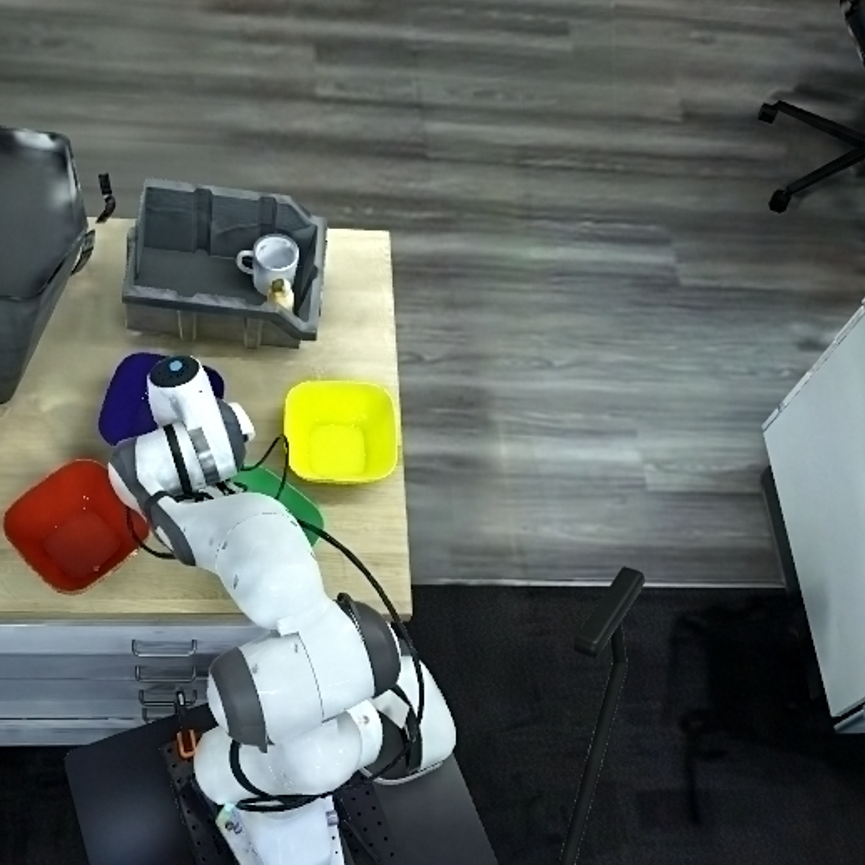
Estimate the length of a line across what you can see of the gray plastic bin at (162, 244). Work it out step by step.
Physical size ≈ 35.5 cm
Edge pixels: (126, 254), (323, 279)
Size in the image = √((323 - 126)² + (279 - 254)²) = 199 px
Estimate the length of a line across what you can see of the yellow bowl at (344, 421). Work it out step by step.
Physical size ≈ 18.2 cm
Edge pixels: (340, 380), (340, 482)
Size in the image = 482 - 380 = 102 px
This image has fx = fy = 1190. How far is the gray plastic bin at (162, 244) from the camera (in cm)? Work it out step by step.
Distance from the camera = focal length × physical size / size in the image = 1190 × 35.5 / 199 = 212.3 cm
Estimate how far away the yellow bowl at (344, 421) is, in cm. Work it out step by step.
Distance from the camera = focal length × physical size / size in the image = 1190 × 18.2 / 102 = 212.3 cm
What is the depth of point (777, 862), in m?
2.744
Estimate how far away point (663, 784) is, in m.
2.803
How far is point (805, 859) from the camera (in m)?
2.757
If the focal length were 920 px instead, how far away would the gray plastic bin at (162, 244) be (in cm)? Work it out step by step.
Distance from the camera = focal length × physical size / size in the image = 920 × 35.5 / 199 = 164.1 cm
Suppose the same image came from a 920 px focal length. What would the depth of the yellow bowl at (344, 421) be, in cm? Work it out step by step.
Distance from the camera = focal length × physical size / size in the image = 920 × 18.2 / 102 = 164.2 cm
